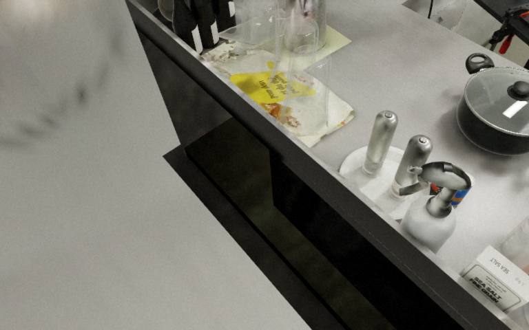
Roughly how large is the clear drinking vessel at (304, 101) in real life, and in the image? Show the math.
Actual size ~ 24.8 cm
Opposite edges: (302, 135), (309, 44)
Apparent size = sqrt((309 - 302)**2 + (135 - 44)**2) = 91 px
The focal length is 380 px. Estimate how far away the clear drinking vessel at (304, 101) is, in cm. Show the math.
Depth = focal length * actual size / apparent size = 380 * 24.8 / 91 = 103.6 cm
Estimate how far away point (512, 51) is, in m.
2.586
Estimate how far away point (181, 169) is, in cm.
218.9
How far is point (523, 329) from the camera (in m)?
0.699
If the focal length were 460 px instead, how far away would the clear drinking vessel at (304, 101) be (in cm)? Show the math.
Depth = focal length * actual size / apparent size = 460 * 24.8 / 91 = 125.4 cm
